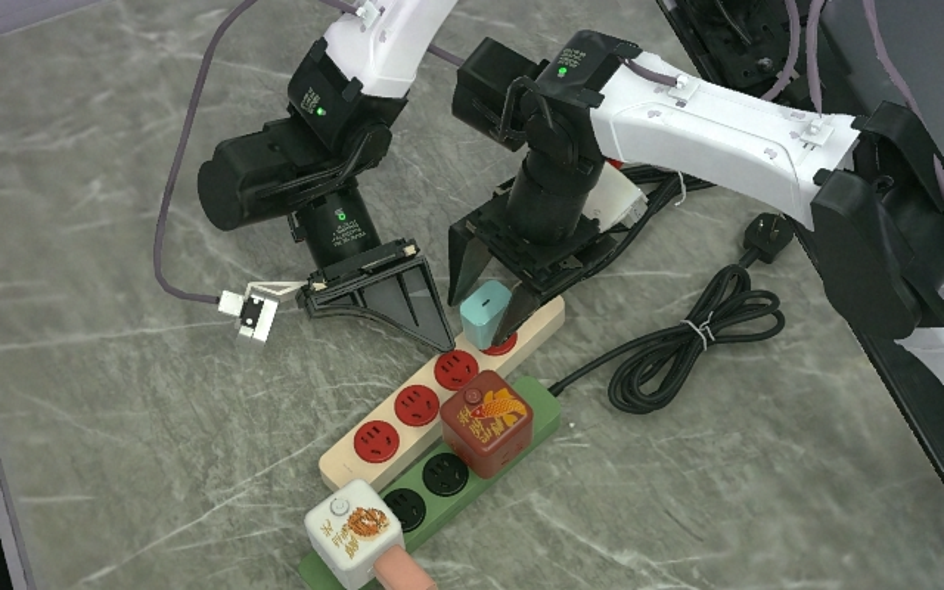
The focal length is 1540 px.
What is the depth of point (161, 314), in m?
1.337
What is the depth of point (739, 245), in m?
1.350
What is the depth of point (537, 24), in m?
1.473
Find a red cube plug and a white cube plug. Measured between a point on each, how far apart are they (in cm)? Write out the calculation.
Red cube plug: at (494, 428), depth ≈ 117.8 cm
White cube plug: at (363, 528), depth ≈ 114.3 cm
Offset across the image ≈ 12.2 cm
Depth offset = 117.8 - 114.3 = 3.5 cm
Straight-line distance = sqrt(offset across the image^2 + depth offset^2) = sqrt(12.2^2 + 3.5^2) = 12.7 cm
